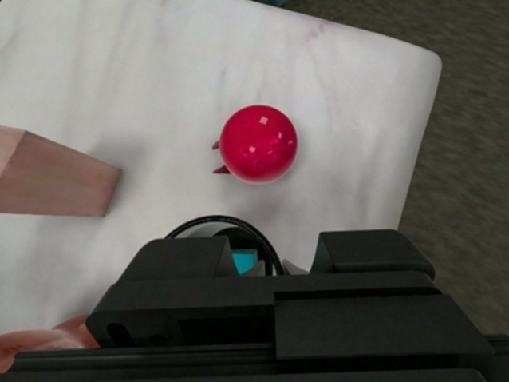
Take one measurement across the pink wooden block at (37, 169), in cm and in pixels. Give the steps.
True span ≈ 6.1 cm
Opposite edges: (29, 214), (43, 137)
Apparent span = √((43 - 29)² + (214 - 137)²) = 78 px
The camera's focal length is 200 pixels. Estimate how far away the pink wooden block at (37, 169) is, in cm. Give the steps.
Distance from the camera = focal length · true span / apparent span = 200 · 6.1 / 78 = 15.6 cm
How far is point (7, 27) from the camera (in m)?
0.312
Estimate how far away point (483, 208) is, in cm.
93.4
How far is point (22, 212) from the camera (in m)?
0.153
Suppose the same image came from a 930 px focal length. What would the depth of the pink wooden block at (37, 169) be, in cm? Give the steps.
Distance from the camera = focal length · true span / apparent span = 930 · 6.1 / 78 = 72.7 cm
